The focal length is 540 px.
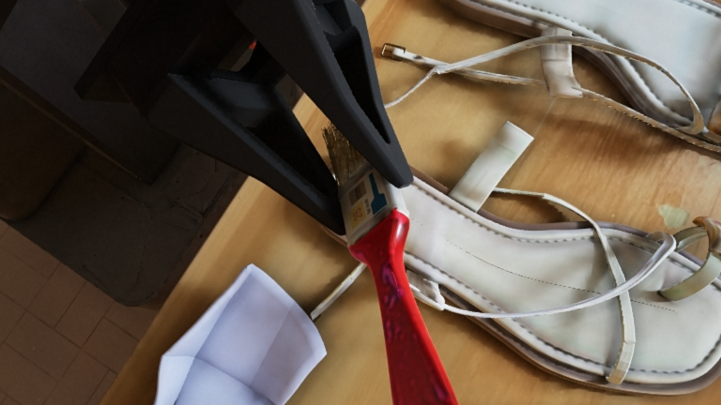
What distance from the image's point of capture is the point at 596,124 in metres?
0.359

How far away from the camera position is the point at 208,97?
0.590 feet

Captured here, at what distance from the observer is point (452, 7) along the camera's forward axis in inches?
15.03

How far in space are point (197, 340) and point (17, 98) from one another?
692mm

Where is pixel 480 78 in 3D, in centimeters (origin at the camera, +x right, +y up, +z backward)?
(7.8, 8.2, -36.2)

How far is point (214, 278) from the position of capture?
34.1 centimetres

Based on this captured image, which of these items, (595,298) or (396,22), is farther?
(396,22)

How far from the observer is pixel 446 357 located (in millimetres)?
323

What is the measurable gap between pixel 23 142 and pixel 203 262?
663 millimetres

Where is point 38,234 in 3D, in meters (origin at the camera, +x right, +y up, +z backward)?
(-0.556, -0.056, -0.911)

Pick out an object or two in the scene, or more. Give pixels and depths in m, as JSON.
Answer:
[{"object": "white strap", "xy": [618, 377], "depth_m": 0.298}, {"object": "red handled paint brush", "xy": [411, 386], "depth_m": 0.130}, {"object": "white sandal", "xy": [679, 34], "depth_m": 0.361}]

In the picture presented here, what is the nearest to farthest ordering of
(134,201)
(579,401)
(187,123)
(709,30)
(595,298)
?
1. (187,123)
2. (595,298)
3. (579,401)
4. (709,30)
5. (134,201)

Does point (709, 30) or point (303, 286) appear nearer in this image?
point (303, 286)

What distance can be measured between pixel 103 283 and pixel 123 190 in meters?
0.163

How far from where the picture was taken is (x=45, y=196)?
3.044ft

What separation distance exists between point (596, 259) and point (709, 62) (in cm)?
16.1

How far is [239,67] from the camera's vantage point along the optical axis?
98.2 centimetres

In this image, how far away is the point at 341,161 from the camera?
212mm
